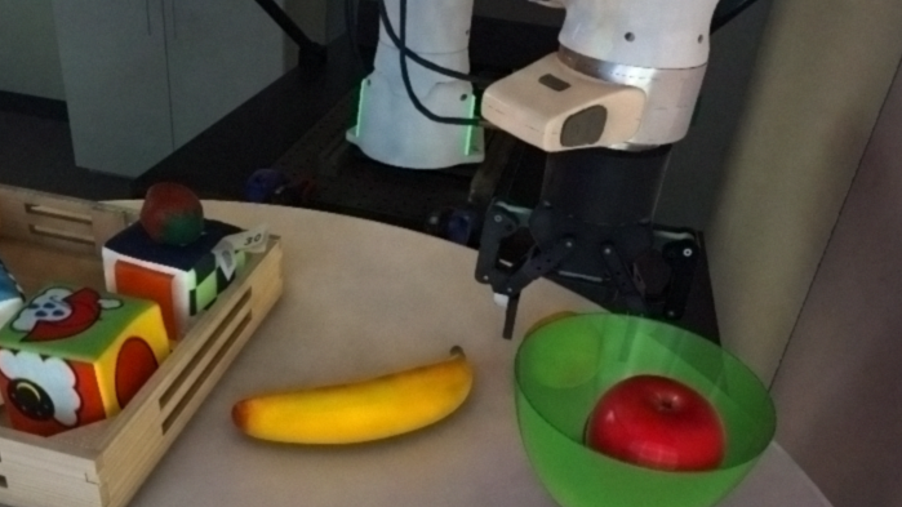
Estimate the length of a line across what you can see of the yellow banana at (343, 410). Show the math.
True size: about 15.8 cm
Edge pixels: (250, 434), (472, 378)
Size in pixels = sqrt((472 - 250)^2 + (434 - 378)^2) = 229 px
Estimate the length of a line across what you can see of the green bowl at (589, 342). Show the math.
True size: about 14.8 cm
Edge pixels: (518, 423), (776, 423)
Size in pixels = 776 - 518 = 258 px
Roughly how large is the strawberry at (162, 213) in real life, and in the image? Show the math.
True size: about 4.3 cm
Edge pixels: (140, 213), (203, 213)
Size in pixels = 203 - 140 = 63 px
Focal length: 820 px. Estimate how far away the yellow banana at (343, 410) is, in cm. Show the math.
Depth = focal length * true size / size in pixels = 820 * 15.8 / 229 = 56.6 cm
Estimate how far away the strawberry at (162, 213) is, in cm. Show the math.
Depth = focal length * true size / size in pixels = 820 * 4.3 / 63 = 56.0 cm
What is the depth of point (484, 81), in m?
0.601
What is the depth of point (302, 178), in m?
1.010
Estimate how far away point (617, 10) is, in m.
0.447
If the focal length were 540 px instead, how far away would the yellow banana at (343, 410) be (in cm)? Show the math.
Depth = focal length * true size / size in pixels = 540 * 15.8 / 229 = 37.3 cm
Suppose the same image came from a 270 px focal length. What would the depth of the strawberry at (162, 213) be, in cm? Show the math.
Depth = focal length * true size / size in pixels = 270 * 4.3 / 63 = 18.4 cm
